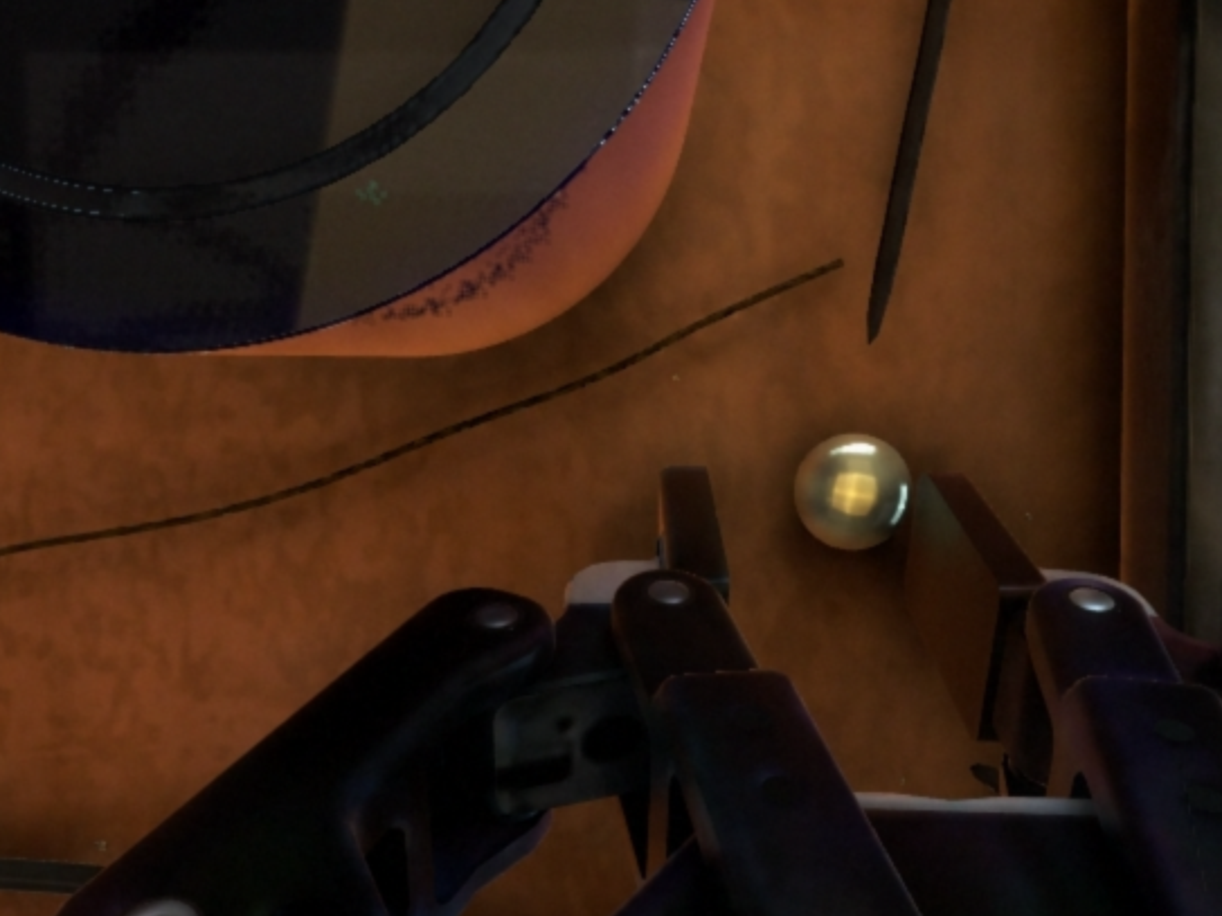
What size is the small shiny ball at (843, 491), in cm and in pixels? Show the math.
Physical size ≈ 1.7 cm
Opposite edges: (794, 491), (911, 491)
Apparent size = 911 - 794 = 117 px
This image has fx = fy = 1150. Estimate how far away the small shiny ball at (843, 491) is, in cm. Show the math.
Depth = focal length · physical size / apparent size = 1150 · 1.7 / 117 = 16.7 cm
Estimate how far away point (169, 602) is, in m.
0.18
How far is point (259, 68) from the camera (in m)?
0.08
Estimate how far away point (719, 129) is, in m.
0.17
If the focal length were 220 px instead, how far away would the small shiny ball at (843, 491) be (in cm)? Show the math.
Depth = focal length · physical size / apparent size = 220 · 1.7 / 117 = 3.2 cm
